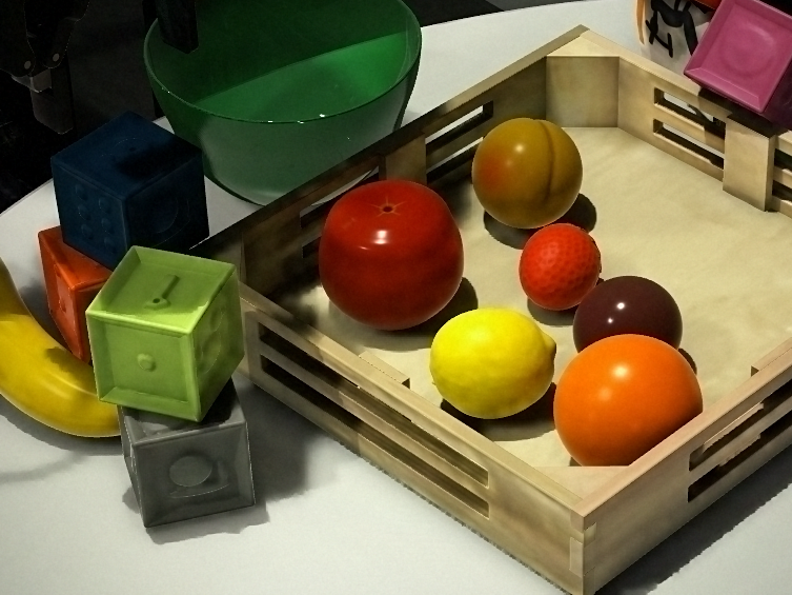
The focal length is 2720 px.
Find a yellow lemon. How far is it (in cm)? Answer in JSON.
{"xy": [514, 363], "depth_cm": 131.8}
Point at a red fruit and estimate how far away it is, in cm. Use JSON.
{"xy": [365, 235], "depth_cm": 136.9}
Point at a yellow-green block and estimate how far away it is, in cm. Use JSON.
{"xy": [184, 329], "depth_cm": 124.1}
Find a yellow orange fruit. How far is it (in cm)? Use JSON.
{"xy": [528, 178], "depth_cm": 143.3}
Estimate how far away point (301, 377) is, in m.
1.340
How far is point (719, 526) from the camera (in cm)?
129.6
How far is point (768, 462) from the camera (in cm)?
133.1
